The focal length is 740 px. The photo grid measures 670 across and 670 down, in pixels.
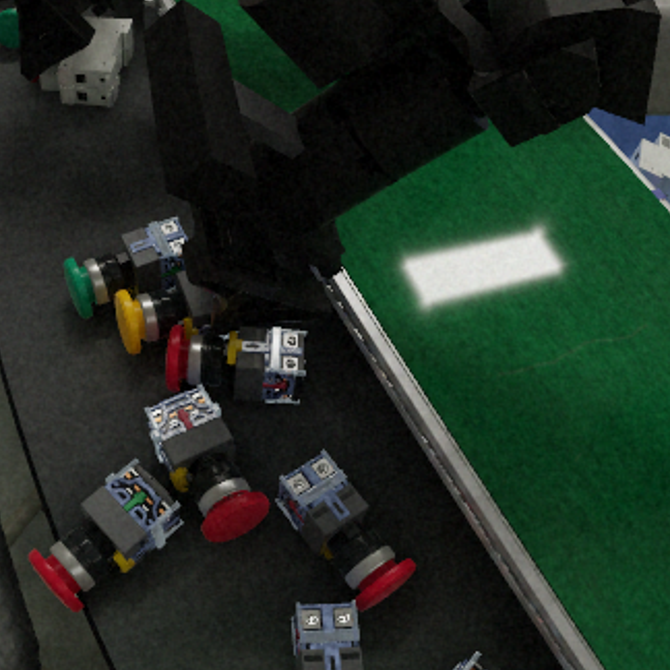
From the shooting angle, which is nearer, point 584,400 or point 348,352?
point 584,400

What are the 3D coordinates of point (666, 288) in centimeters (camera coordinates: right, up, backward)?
(22.0, 3.2, -45.5)

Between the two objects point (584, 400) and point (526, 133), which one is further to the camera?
point (584, 400)

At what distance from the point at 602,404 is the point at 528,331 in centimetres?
6.0

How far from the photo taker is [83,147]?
539 millimetres

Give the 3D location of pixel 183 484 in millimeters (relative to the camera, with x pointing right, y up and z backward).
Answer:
(-84, -81, -391)

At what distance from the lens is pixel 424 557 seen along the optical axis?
39.9cm

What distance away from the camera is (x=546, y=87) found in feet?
0.89

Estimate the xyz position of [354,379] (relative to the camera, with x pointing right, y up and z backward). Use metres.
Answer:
(0.012, -0.028, -0.458)

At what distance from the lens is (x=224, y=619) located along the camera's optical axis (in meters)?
0.36

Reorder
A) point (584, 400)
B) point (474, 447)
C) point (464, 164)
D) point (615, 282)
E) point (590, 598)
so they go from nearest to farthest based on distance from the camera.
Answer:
point (590, 598) < point (474, 447) < point (584, 400) < point (615, 282) < point (464, 164)

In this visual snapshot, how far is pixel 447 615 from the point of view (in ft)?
1.25

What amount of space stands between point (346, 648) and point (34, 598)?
88.5cm

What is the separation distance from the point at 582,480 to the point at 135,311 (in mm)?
270

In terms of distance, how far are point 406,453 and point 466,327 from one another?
0.09 m

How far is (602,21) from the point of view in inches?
10.17

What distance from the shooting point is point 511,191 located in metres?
0.48

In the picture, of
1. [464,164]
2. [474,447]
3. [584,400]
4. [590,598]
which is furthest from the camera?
[464,164]

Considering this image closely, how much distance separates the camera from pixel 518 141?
297 mm

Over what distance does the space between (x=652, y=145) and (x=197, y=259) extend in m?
0.45

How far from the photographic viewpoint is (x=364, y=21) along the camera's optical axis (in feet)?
0.90

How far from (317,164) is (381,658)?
0.25 metres

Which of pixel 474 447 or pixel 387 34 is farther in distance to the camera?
pixel 474 447
